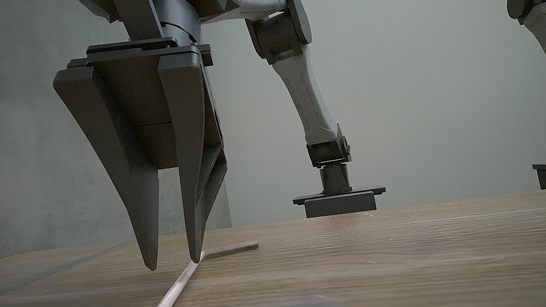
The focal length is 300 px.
Input: Estimate the camera's range to the spot at pixel (139, 250).
Output: 33.9 cm
Input: If you measured from the camera, would the spot at pixel (210, 240) or the spot at pixel (41, 132) be closer?
Output: the spot at pixel (210, 240)
Input: depth check: the spot at pixel (262, 259) vs the spot at pixel (165, 86), which is farther
Output: the spot at pixel (262, 259)
Input: camera to the spot at pixel (418, 280) distance pls
Output: 14.3 cm
Input: In this picture, how far from the camera is the spot at pixel (386, 221)?
Output: 29.0 cm
